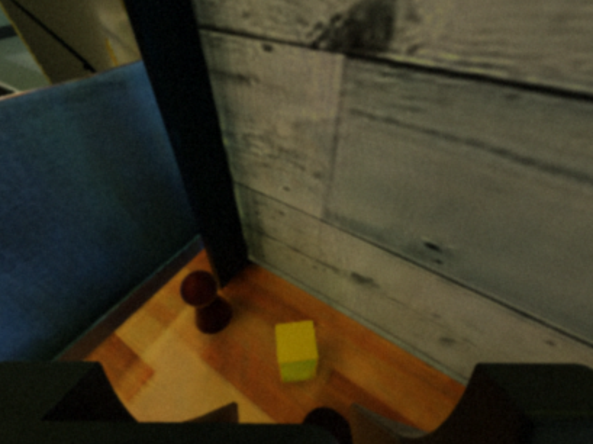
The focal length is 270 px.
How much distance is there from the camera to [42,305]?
0.26m

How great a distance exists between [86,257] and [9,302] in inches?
2.60

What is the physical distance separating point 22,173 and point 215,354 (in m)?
0.23

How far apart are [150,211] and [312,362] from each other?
0.26 metres

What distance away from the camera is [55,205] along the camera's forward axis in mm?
245

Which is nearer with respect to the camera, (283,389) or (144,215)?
(283,389)

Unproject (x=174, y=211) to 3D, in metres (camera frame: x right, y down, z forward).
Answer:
(-0.164, -0.013, 0.357)

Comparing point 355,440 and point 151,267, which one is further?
point 151,267

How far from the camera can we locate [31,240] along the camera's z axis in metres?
0.24

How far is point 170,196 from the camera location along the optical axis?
344 millimetres

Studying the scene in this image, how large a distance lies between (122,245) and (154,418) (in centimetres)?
18.2

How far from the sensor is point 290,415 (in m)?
0.22

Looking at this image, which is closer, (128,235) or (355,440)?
(355,440)

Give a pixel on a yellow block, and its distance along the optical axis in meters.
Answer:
(295, 351), 0.198 meters

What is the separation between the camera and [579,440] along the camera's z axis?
39mm

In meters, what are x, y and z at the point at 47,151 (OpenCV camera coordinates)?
(-0.217, -0.060, 0.230)

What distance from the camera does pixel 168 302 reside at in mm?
286

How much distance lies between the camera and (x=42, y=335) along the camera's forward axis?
0.897 ft
